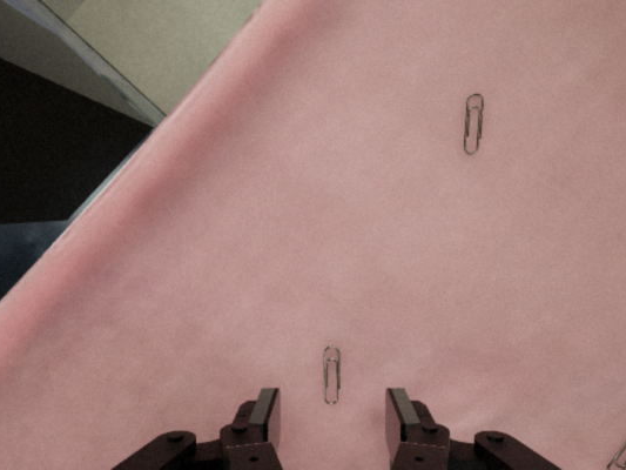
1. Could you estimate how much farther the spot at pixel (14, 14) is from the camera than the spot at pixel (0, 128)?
0.108 m
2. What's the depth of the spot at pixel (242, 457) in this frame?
0.135 m
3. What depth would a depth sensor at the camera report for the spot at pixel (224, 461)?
0.146 m
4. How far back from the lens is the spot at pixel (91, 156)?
0.511 m
